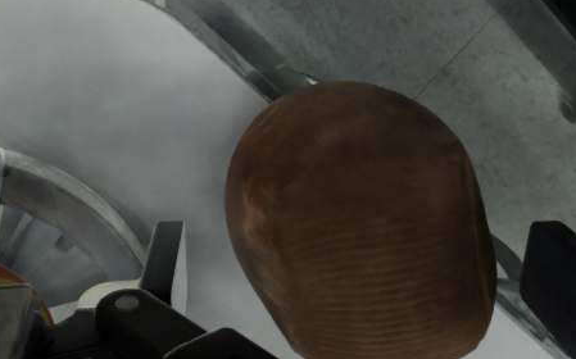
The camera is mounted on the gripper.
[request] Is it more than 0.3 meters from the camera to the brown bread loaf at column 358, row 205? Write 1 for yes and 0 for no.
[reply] 0
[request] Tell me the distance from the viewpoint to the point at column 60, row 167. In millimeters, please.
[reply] roughly 191 millimeters
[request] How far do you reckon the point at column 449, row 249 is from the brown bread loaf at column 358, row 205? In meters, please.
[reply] roughly 0.025 meters
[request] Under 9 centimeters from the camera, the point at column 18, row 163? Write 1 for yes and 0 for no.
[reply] 0
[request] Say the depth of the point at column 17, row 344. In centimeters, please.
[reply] roughly 9.1 centimeters
